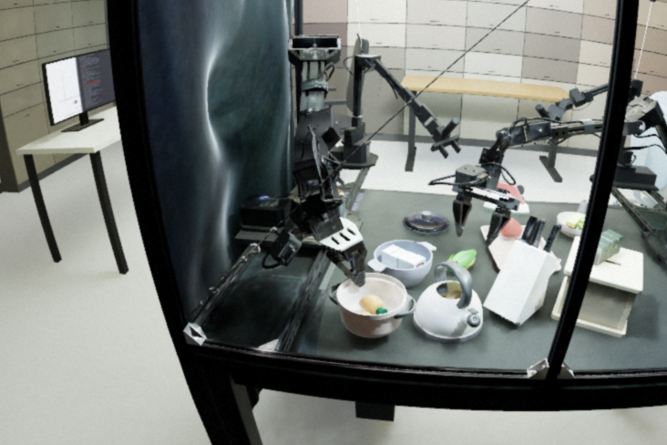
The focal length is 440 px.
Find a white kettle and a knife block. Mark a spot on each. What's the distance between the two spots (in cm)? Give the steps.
White kettle: pixel (439, 311), depth ≈ 71.7 cm
Knife block: pixel (528, 273), depth ≈ 74.7 cm
Offset across the image ≈ 17.3 cm
Depth offset = 74.7 - 71.7 = 3.0 cm
Straight-line distance = √(offset across the image² + depth offset²) = √(17.3² + 3.0²) = 17.6 cm
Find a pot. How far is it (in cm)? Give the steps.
Location: (350, 299)
Edges: (341, 319), (404, 287)
Apparent size = √((404 - 341)² + (319 - 287)²) = 71 px
Actual size ≈ 12.0 cm
Depth = focal length · actual size / apparent size = 440 · 12.0 / 71 = 74.4 cm
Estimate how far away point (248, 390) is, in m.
1.114
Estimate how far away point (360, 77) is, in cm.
137.9
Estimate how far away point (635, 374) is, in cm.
61.3
